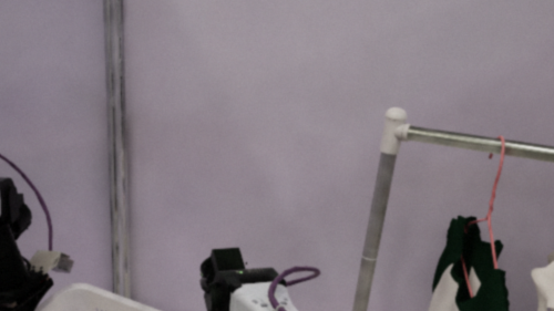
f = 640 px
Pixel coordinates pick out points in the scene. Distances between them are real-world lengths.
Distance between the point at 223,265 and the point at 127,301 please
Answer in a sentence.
The actual distance between the point at 223,265 and the point at 127,301 is close to 33.3 cm.
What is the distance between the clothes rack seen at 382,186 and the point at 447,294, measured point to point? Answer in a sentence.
The segment joining the clothes rack seen at 382,186 and the point at 447,294 has a length of 18.0 cm.
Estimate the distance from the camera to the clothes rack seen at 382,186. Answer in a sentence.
The distance between the lens and the clothes rack seen at 382,186 is 91.7 cm.
